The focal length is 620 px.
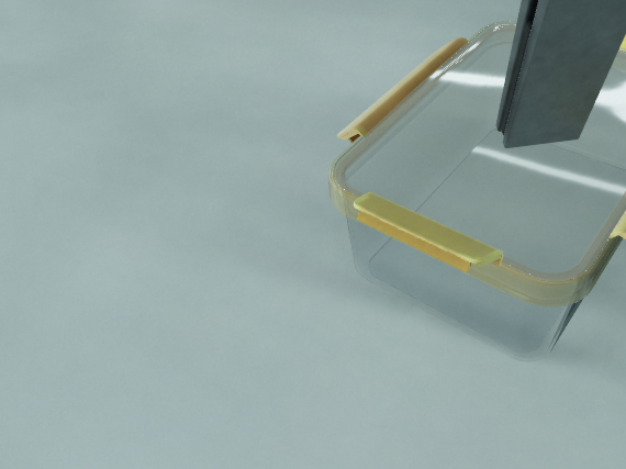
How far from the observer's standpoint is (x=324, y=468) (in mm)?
282

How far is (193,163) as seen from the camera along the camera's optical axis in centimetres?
44.6

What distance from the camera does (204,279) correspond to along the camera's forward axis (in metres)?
0.368

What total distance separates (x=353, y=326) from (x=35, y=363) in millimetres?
173

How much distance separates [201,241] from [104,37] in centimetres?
30.8

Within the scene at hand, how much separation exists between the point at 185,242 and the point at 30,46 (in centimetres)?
33.4

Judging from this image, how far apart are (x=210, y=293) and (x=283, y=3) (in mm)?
365

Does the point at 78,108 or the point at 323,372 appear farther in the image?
the point at 78,108

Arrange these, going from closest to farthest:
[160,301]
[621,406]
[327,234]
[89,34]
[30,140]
1. [621,406]
2. [160,301]
3. [327,234]
4. [30,140]
5. [89,34]

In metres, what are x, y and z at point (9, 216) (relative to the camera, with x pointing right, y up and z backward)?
(-0.207, 0.012, -0.423)

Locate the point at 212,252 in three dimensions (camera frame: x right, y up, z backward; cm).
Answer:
(-6.2, -1.1, -38.3)

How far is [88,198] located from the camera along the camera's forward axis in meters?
0.429

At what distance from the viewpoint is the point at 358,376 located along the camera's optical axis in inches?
12.33

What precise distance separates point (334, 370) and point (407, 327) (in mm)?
47

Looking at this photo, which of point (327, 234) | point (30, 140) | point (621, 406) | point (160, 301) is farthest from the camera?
point (30, 140)

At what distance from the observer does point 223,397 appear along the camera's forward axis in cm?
31.2

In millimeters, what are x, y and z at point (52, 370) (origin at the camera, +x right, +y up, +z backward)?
(-139, -73, -332)

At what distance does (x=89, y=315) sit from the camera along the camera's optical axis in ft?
1.169

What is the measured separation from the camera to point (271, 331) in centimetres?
33.7

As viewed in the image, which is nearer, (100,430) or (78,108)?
(100,430)

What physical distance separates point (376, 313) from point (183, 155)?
20.0 centimetres

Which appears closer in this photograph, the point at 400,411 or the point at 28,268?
the point at 400,411

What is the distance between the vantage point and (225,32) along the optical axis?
1.900 feet
